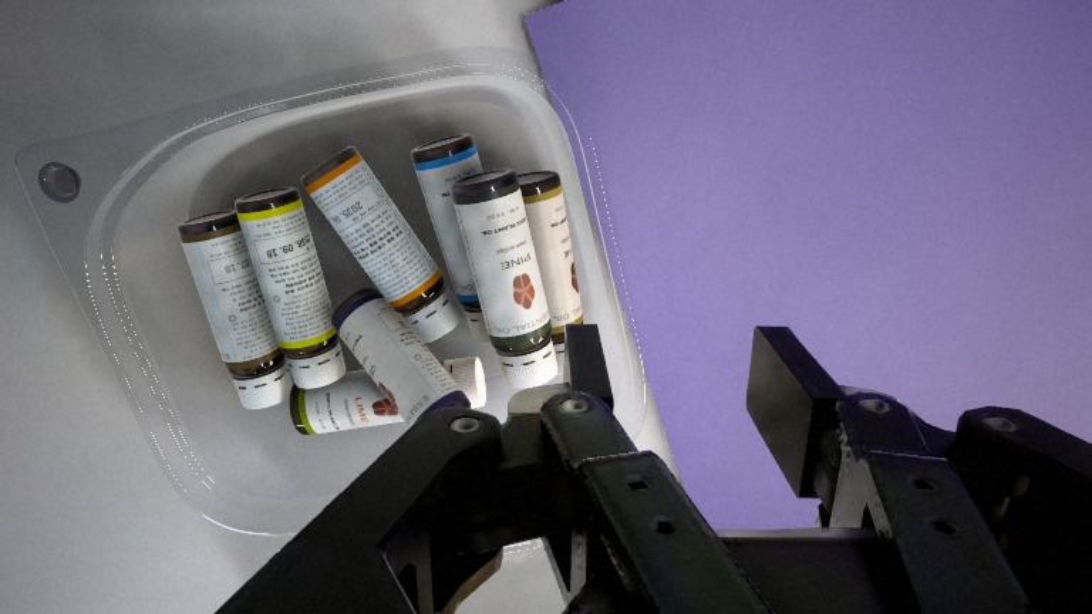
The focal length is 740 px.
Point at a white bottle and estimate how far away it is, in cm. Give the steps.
Location: (300, 324)
Edges: (264, 190), (311, 355)
Span in the image = √((311 − 264)² + (355 − 190)²) = 172 px
Actual span ≈ 6.6 cm
Distance = focal length × actual span / span in the image = 740 × 6.6 / 172 = 28.4 cm
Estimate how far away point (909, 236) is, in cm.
29.5
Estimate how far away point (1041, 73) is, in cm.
27.2
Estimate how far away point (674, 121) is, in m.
0.279
